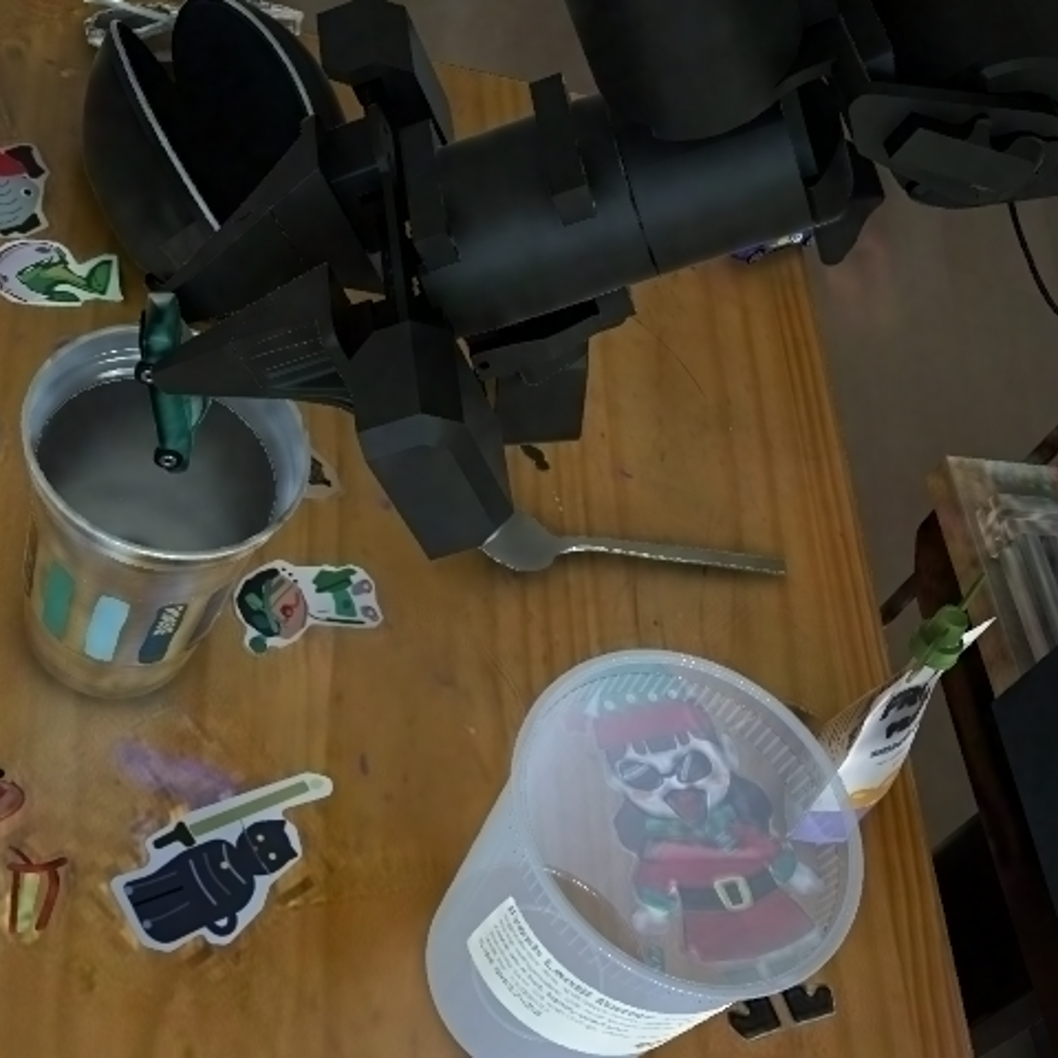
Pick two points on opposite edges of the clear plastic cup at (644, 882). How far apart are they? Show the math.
Physical size ≈ 11.2 cm
Edges: (489, 811), (824, 965)
Size in pixels = √((824 - 489)² + (965 - 811)²) = 369 px
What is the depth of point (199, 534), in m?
0.676
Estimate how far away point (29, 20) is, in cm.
86.3
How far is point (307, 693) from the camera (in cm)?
69.3
